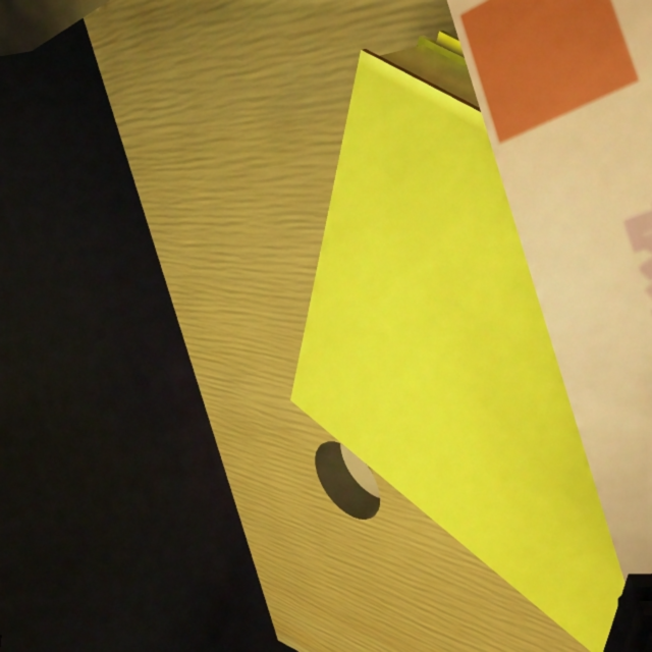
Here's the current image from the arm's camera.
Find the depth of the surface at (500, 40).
7.6 in

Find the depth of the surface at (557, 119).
7.3 in

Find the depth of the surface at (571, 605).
11.7 in

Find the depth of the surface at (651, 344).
6.8 in

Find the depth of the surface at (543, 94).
7.4 in

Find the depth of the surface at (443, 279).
10.9 in

